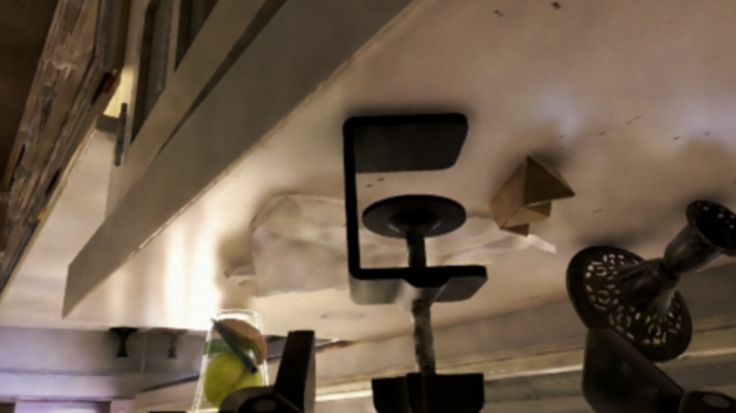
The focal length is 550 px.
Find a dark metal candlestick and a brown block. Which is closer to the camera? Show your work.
Dark metal candlestick: pixel (661, 282), depth ≈ 35.4 cm
Brown block: pixel (531, 180), depth ≈ 27.0 cm
Depths: 27.0 < 35.4
Closer: brown block
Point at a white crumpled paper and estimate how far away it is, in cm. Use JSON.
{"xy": [300, 235], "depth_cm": 32.4}
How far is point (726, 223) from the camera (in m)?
0.33
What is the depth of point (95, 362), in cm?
178.9
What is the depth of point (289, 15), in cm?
24.7
